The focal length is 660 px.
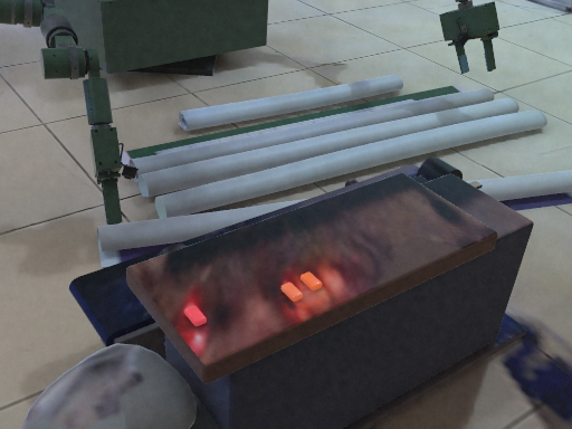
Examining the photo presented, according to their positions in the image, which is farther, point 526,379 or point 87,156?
point 87,156

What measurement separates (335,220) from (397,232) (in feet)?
0.266

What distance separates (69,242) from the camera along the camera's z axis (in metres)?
1.225

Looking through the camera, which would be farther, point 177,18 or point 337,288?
point 177,18

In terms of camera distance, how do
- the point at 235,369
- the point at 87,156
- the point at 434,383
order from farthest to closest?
the point at 87,156
the point at 434,383
the point at 235,369

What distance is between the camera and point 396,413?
0.941 meters

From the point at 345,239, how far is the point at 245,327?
205 mm

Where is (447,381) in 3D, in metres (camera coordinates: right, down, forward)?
(0.242, 0.250, 0.994)

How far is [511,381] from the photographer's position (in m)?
1.007

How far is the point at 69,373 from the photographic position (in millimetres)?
736

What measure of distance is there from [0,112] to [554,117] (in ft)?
4.805

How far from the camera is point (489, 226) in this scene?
2.995 ft

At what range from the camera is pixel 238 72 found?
6.460 ft

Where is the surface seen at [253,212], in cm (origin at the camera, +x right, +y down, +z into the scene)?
(-6.3, -0.3, 126.6)

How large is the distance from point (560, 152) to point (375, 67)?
652 millimetres

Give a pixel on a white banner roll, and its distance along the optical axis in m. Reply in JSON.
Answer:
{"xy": [302, 173], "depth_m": 1.415}

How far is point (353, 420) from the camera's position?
2.943 ft

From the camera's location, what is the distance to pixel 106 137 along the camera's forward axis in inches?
44.65
